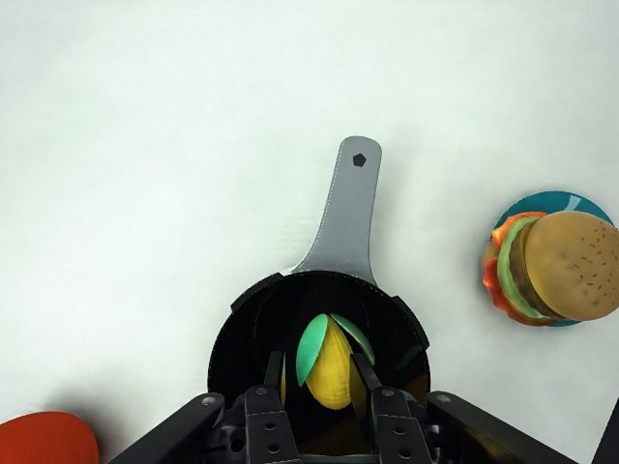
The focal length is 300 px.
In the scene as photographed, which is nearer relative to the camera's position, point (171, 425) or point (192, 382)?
point (171, 425)

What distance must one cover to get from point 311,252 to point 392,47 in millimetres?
187

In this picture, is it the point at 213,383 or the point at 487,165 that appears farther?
the point at 487,165

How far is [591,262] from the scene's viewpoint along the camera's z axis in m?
0.172

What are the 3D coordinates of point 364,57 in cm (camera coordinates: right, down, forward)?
(4.3, -13.8, 24.1)

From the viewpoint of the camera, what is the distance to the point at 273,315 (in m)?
0.232

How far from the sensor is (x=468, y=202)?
0.242 meters

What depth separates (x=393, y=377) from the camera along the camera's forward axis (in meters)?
0.194

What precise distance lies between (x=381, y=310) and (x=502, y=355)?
0.113 m

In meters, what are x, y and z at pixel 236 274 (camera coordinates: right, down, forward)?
(-0.057, 0.033, 0.233)

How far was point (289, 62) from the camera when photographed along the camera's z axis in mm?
238

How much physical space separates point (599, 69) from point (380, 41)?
174 millimetres

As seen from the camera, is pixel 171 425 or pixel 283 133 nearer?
pixel 171 425

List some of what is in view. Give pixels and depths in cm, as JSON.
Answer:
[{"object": "yellow corn", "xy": [324, 363], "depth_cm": 18.5}, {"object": "toy burger", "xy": [578, 271], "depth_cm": 17.4}]

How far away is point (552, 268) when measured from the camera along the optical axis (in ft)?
0.588

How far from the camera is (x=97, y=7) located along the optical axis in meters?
0.232

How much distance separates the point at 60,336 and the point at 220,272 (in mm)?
133

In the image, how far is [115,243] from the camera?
0.230 meters
